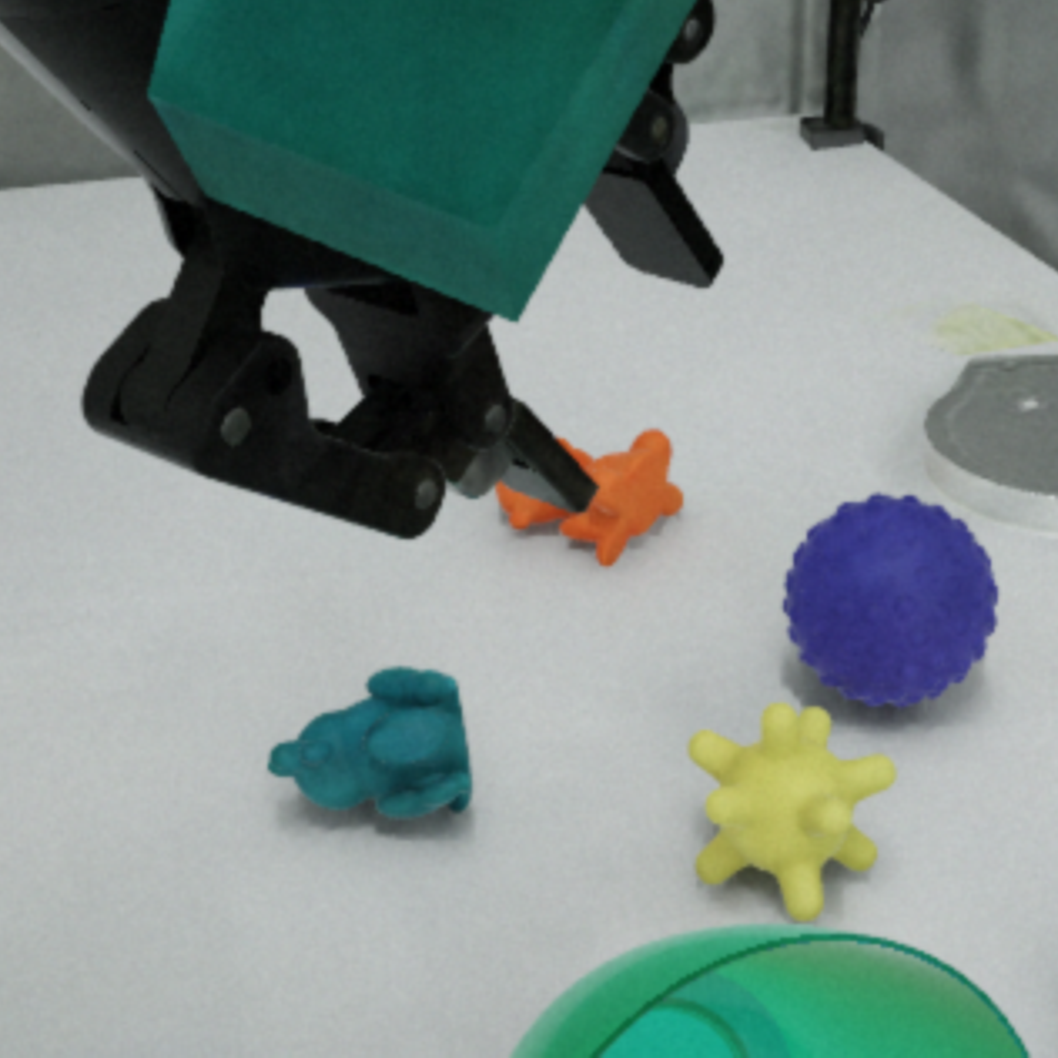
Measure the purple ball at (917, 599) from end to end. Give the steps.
True size ≈ 8.4 cm
Edge pixels: (784, 599), (997, 599)
Apparent size = 997 − 784 = 213 px
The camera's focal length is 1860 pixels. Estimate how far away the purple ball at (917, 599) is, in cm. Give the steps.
Distance from the camera = focal length × true size / apparent size = 1860 × 8.4 / 213 = 73.4 cm
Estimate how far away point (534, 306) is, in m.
1.134
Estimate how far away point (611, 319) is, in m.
1.116
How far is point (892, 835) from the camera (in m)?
0.685
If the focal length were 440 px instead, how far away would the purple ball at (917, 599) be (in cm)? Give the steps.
Distance from the camera = focal length × true size / apparent size = 440 × 8.4 / 213 = 17.4 cm
